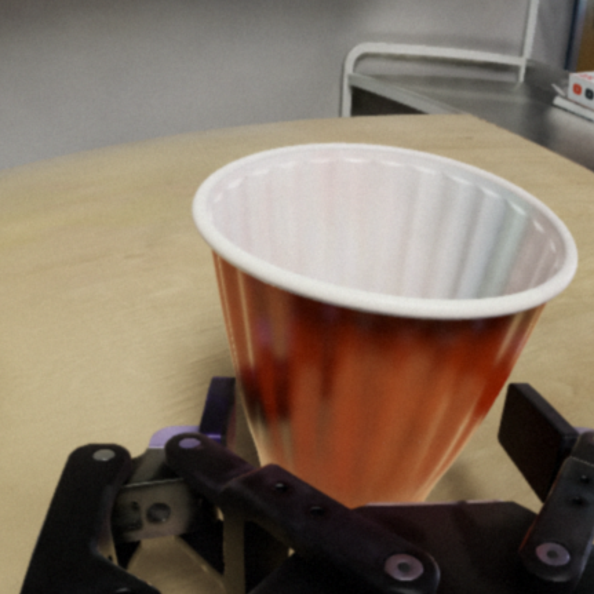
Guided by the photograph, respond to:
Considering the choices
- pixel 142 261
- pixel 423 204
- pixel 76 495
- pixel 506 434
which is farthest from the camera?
pixel 142 261

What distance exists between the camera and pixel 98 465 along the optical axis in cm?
9.9

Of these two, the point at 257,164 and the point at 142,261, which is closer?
the point at 257,164

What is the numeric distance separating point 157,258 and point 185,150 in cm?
22.9

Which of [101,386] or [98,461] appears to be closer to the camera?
[98,461]

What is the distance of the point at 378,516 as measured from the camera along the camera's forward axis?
9.1 cm

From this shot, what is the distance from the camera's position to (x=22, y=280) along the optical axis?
1.004ft

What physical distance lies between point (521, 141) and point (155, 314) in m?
0.570

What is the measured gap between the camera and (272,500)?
0.084 m

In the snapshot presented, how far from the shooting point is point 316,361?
114 millimetres

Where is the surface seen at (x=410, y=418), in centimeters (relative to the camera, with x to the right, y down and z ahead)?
(2.7, 2.8, 11.9)

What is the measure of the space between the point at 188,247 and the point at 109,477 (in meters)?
0.259

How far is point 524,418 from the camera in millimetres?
145

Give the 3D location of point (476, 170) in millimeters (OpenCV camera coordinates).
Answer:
(58, -42, 163)

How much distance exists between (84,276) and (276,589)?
0.907ft

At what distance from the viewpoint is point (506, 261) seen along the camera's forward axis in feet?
0.516

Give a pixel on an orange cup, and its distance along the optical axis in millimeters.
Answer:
(334, 243), 189 millimeters

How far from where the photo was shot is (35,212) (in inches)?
15.55
